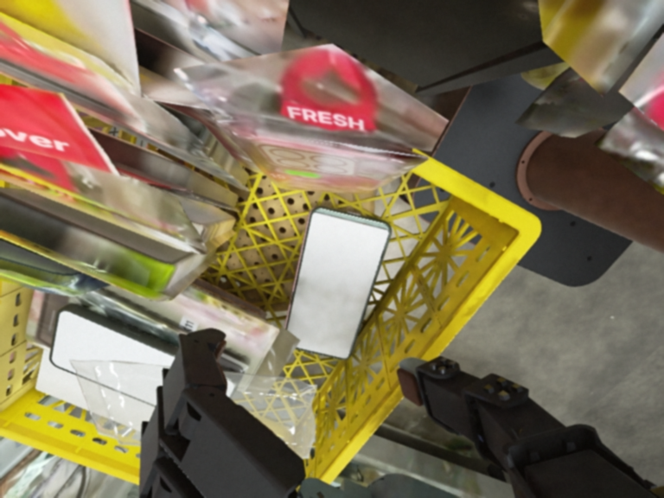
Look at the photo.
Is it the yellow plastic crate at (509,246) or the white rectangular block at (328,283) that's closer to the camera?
The yellow plastic crate
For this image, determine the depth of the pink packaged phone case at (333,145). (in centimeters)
About 13.4 centimeters
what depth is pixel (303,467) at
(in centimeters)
About 10.1 centimeters
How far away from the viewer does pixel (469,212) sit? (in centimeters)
About 26.6 centimeters
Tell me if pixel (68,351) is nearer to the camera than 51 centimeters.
Yes
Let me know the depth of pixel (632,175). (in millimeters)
About 431 millimeters
